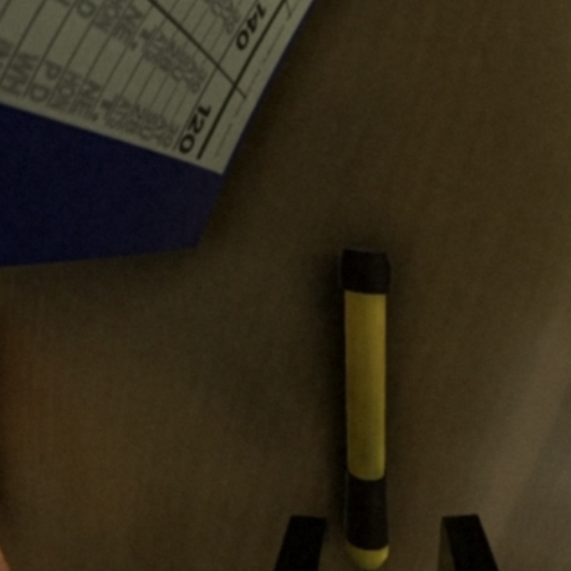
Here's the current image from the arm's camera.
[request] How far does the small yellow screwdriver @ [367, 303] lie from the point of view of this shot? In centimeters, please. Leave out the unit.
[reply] 9.4
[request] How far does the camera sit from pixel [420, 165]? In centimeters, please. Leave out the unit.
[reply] 9.8
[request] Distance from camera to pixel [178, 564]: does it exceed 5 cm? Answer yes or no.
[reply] yes
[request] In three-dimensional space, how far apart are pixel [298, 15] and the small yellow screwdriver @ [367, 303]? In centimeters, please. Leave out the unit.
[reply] 6.3
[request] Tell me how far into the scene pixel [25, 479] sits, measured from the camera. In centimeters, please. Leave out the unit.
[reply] 14.1
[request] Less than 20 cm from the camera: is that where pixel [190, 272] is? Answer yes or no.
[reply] yes
